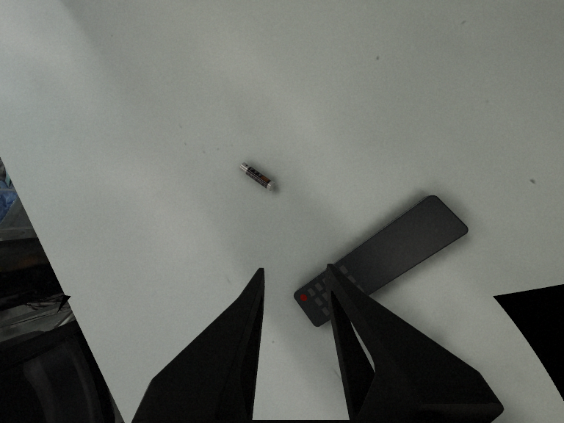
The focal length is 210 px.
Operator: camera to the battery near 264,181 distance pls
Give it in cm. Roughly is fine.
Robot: Approximately 22 centimetres.
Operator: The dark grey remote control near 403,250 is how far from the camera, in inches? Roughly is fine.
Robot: Approximately 7 inches.
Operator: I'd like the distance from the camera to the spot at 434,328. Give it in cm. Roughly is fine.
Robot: Approximately 18 centimetres.
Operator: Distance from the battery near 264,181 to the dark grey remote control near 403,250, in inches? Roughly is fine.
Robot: Approximately 6 inches.
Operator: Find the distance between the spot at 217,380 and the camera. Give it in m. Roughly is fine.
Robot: Approximately 0.05 metres.
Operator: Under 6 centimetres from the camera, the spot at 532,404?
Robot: No.
